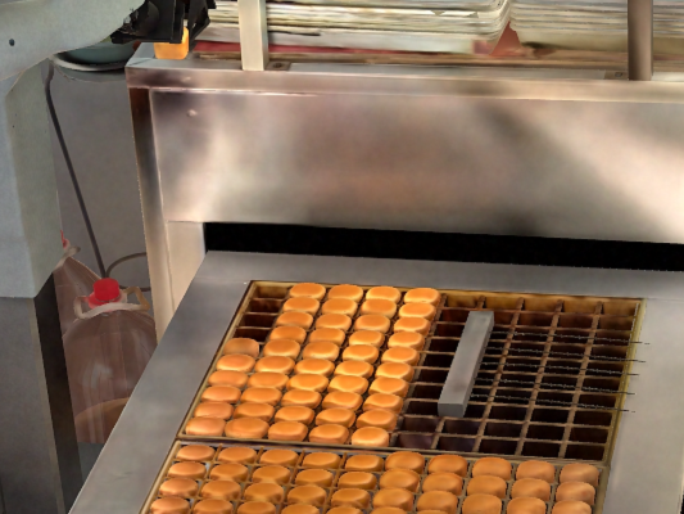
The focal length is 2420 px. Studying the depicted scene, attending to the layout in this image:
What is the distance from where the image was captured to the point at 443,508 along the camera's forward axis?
353.3cm

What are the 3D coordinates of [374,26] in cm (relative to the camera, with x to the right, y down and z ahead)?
(5.4, -38.9, 409.4)

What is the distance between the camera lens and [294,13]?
4.13 meters

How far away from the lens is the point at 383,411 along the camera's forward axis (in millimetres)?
3765

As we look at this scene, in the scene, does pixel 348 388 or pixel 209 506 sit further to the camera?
pixel 348 388

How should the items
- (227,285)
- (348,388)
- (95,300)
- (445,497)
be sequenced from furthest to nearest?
(95,300)
(227,285)
(348,388)
(445,497)

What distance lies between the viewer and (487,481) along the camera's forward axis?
3576mm

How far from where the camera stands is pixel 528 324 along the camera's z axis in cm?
403.6

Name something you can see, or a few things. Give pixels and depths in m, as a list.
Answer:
- golden loaf [366, 354]: 3.923 m

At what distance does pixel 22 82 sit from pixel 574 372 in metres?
1.05

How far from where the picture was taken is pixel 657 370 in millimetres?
3842

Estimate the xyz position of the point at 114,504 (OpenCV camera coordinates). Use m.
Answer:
(-0.339, 0.368, 3.614)

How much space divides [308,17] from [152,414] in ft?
2.48

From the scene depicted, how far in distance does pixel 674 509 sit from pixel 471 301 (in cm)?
70.7

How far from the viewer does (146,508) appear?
3597 millimetres

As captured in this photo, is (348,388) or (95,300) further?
(95,300)

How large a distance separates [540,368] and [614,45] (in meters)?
0.58

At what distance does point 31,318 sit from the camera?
4.26m
